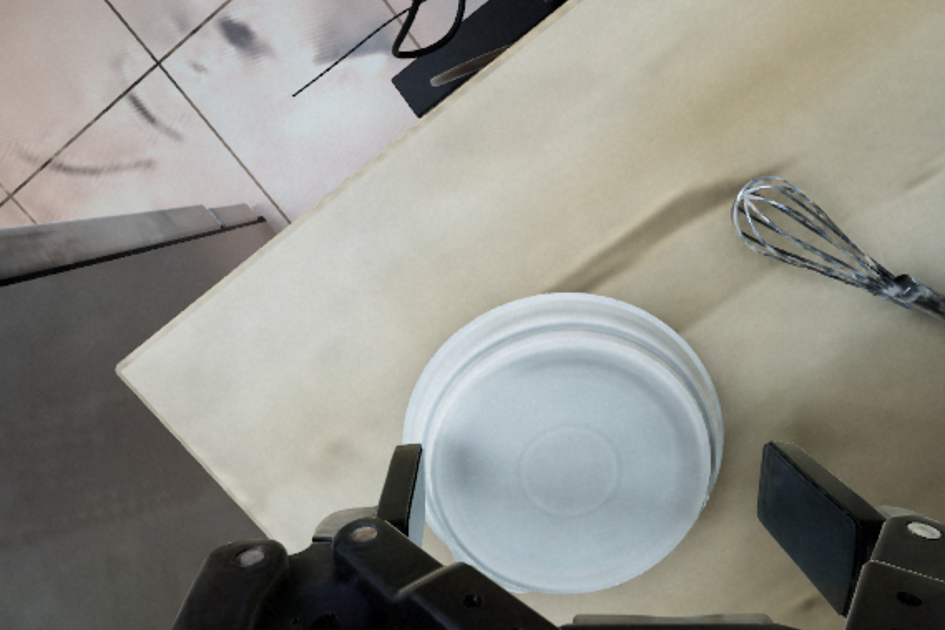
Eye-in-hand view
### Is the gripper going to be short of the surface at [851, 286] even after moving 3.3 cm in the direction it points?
No

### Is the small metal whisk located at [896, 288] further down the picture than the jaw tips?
No

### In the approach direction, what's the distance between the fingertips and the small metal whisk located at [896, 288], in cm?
1.3 cm

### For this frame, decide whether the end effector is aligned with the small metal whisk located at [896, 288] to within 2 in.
No

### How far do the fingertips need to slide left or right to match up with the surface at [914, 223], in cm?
Right by 9.2 cm

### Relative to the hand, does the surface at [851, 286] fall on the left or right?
Right

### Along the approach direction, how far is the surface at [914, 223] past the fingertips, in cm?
1.8 cm

